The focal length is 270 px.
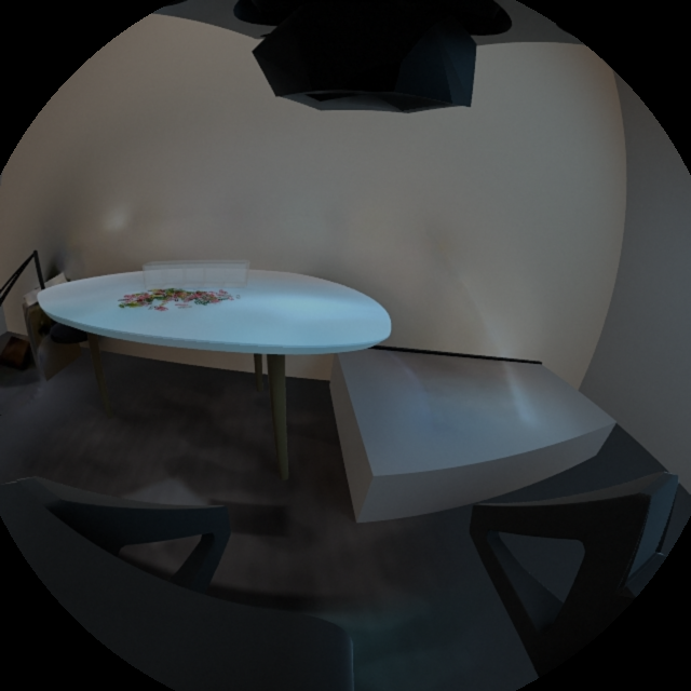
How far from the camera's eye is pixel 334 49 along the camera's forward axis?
0.008 metres

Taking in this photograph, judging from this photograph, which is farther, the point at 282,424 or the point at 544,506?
the point at 282,424

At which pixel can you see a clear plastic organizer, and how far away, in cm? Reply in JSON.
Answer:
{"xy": [156, 276], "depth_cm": 50.3}

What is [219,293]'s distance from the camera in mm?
521

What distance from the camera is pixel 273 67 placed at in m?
0.011

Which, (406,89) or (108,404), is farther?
(108,404)

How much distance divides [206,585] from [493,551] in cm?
10.2

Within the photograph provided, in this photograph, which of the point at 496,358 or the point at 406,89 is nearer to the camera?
the point at 406,89

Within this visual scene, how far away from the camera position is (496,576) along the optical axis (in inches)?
2.23

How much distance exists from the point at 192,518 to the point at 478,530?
103 millimetres

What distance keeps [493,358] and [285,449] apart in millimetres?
1034

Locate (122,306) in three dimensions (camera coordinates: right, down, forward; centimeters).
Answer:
(-42.3, -7.5, 37.4)

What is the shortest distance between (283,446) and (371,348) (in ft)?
1.898

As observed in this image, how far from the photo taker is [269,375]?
509 mm

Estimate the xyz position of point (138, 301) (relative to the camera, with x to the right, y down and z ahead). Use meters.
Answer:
(-0.396, -0.084, 0.395)

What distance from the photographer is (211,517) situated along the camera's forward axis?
0.235 ft

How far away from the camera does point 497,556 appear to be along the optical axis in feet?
0.200

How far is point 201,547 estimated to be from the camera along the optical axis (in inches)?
2.58
